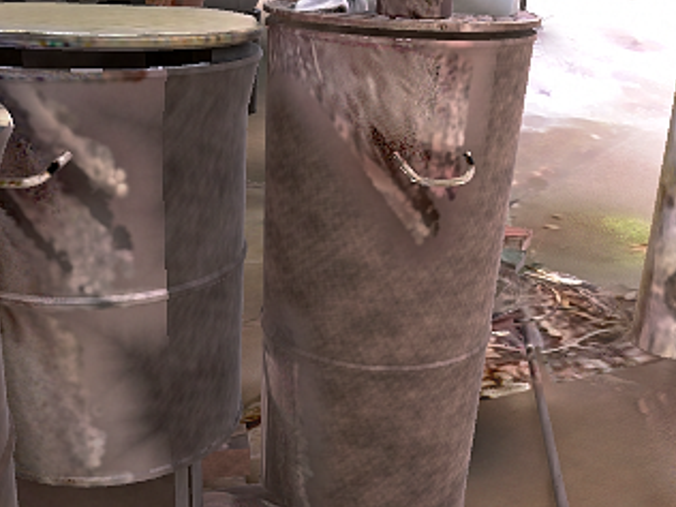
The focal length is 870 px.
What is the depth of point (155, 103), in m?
0.857
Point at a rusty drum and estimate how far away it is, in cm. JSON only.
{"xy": [379, 189], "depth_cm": 111.1}
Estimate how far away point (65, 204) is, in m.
0.875
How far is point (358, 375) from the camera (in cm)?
123.5
